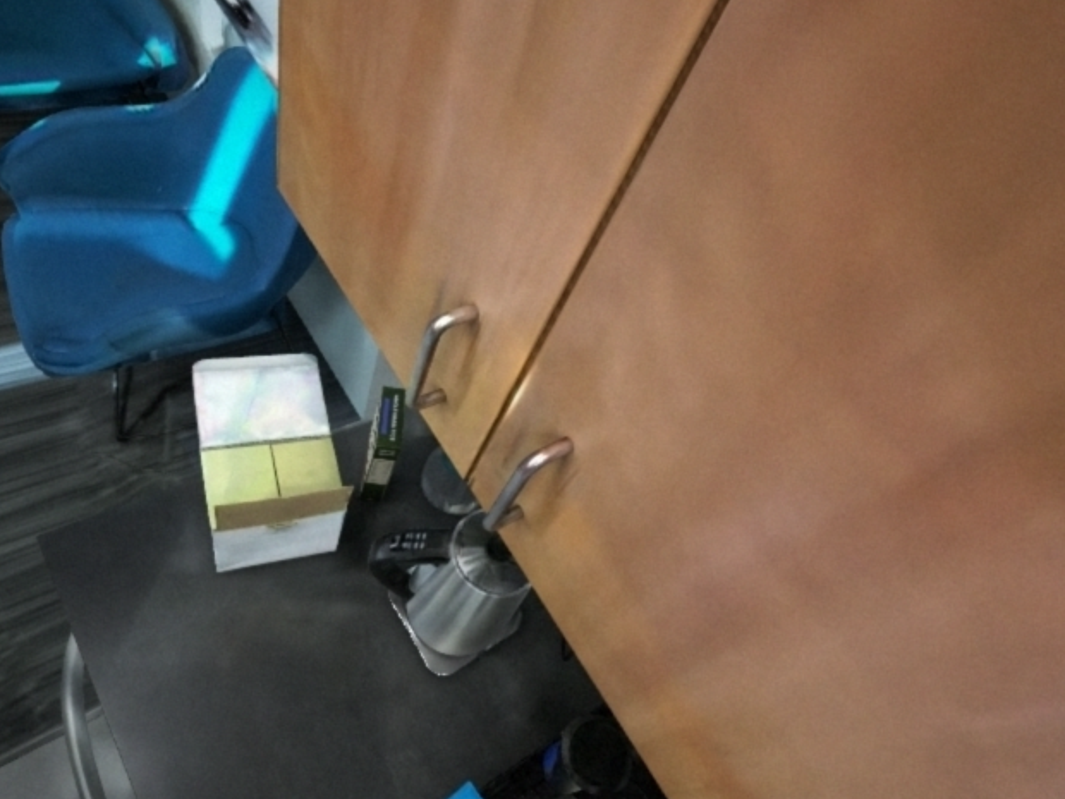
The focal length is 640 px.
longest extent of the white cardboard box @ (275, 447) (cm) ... 28.3
